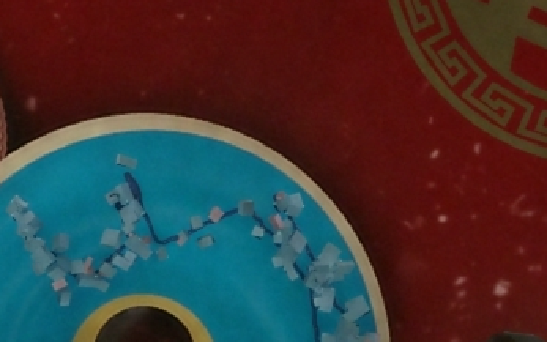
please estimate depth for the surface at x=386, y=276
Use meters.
Maybe 0.185 m.
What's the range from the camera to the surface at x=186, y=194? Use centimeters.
14.9 cm.
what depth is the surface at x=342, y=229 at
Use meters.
About 0.159 m from the camera.
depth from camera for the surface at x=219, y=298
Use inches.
It's about 5.9 in away.
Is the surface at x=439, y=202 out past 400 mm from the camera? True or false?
False
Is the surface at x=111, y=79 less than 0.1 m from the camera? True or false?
False
